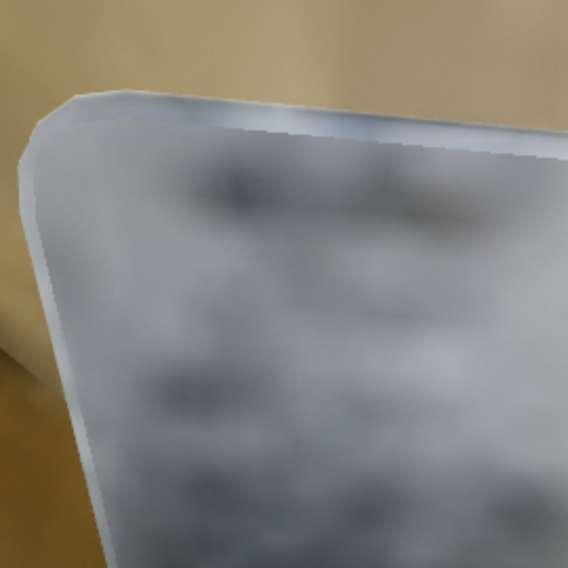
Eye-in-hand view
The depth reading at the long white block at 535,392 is 1.9 inches.
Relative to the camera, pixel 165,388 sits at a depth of 2.2 inches.
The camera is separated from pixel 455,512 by 2.2 inches.
